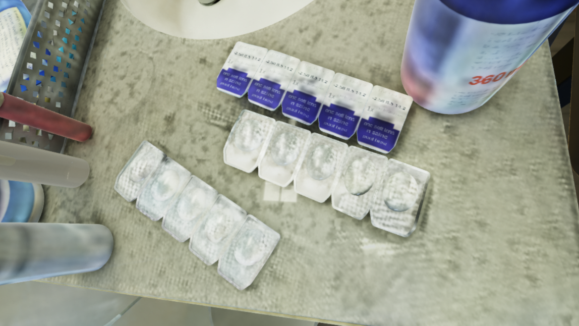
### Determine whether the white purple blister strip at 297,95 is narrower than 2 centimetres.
no

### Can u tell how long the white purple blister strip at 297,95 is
14.5 centimetres

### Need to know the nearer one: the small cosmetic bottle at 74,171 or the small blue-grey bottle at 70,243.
the small blue-grey bottle

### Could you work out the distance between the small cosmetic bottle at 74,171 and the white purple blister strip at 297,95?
19.7 centimetres

